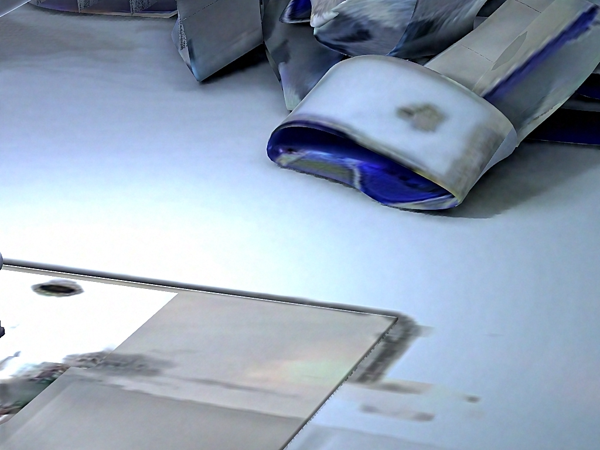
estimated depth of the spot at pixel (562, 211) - 57 cm
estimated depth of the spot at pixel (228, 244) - 57 cm
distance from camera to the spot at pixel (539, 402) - 47 cm
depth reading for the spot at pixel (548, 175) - 60 cm
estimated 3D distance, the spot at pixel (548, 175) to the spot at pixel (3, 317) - 18 cm
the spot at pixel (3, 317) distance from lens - 53 cm
